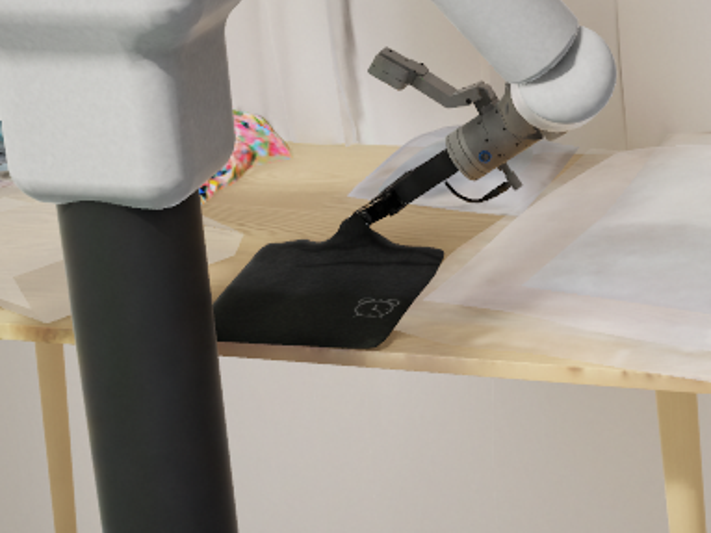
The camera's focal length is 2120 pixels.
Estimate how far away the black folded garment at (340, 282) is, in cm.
233.4
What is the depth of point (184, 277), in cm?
191.1
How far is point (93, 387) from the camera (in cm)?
194.5
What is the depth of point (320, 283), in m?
2.206
